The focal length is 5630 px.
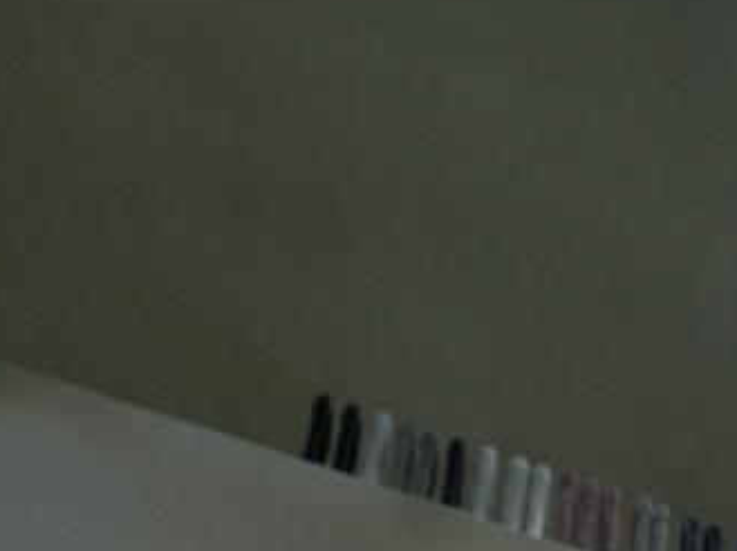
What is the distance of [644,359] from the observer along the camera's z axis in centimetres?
380.8

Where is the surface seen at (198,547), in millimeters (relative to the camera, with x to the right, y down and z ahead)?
(-88, 140, 2899)

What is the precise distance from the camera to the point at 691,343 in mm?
3759

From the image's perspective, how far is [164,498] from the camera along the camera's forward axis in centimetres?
291.1

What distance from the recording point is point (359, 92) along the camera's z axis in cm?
359.2

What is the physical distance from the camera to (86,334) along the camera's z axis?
410.5cm

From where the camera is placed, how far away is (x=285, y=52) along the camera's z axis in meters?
3.576

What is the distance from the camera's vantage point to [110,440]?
2925mm

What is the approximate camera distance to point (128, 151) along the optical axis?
379.2 cm

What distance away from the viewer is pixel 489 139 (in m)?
3.588

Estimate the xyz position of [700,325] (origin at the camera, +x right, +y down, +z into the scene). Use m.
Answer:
(0.219, 0.033, 3.729)

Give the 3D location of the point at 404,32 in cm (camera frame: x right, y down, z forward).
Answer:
(2.2, -15.1, 349.4)

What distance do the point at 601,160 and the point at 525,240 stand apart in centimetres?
16.0
